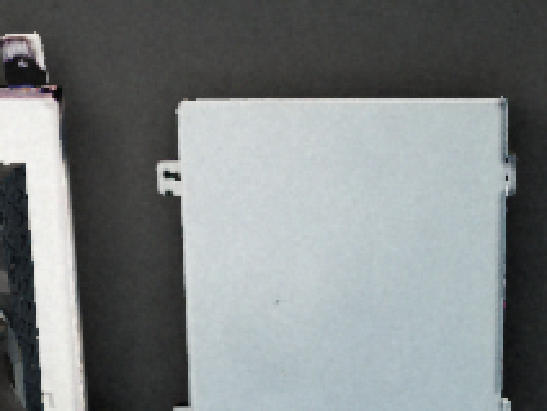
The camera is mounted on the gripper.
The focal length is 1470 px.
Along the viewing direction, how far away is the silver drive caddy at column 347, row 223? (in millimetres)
About 333 millimetres.
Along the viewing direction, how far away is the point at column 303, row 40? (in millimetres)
About 324 millimetres.
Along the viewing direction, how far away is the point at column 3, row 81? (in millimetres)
About 331 millimetres.
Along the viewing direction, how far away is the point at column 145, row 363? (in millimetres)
About 356 millimetres.
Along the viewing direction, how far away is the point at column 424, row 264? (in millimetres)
About 336 millimetres.
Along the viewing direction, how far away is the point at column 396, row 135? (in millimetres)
About 325 millimetres.
